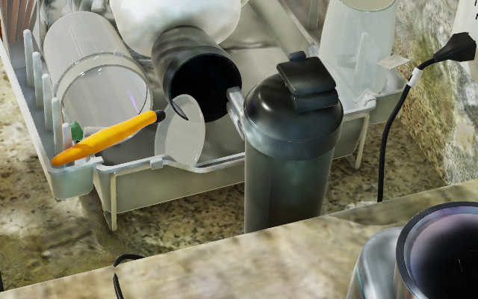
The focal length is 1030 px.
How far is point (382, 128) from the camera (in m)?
1.19
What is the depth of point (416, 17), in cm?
111.3
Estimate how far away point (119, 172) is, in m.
0.99
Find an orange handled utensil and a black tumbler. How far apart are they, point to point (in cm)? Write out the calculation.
Orange handled utensil: at (81, 149), depth ≈ 99.1 cm
Black tumbler: at (205, 62), depth ≈ 115.9 cm
Offset in the image plane ≈ 15.1 cm
Depth offset = 115.9 - 99.1 = 16.8 cm
Straight-line distance = √(offset in the image plane² + depth offset²) = √(15.1² + 16.8²) = 22.6 cm
